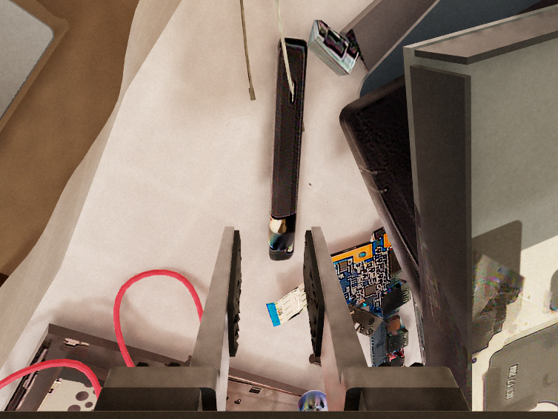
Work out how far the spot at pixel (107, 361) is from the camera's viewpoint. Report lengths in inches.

8.6 in or so.

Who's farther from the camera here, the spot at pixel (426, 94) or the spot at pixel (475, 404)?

The spot at pixel (475, 404) is the farther one.

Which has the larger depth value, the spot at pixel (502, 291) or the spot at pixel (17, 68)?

I think the spot at pixel (17, 68).

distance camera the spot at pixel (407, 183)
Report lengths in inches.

About 7.5 in.

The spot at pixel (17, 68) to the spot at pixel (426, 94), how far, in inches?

About 21.1 in.

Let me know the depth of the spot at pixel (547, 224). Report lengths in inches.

Looks like 7.4 in.

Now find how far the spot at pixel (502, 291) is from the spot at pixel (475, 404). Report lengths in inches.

About 2.5 in.

